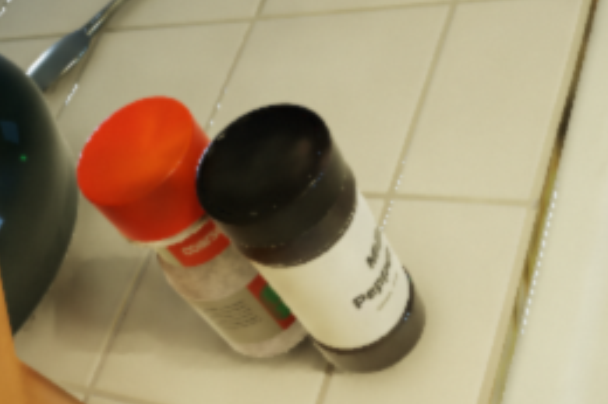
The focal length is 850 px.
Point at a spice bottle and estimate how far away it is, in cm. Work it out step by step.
Position in the image: (349, 328)
Edge pixels: (297, 315), (390, 247)
Apparent size = √((390 − 297)² + (315 − 247)²) = 115 px
Actual size ≈ 3.9 cm
Distance = focal length × actual size ÷ apparent size = 850 × 3.9 ÷ 115 = 28.8 cm
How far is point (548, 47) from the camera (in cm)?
36.3
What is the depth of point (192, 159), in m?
0.26
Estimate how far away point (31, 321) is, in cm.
42.3
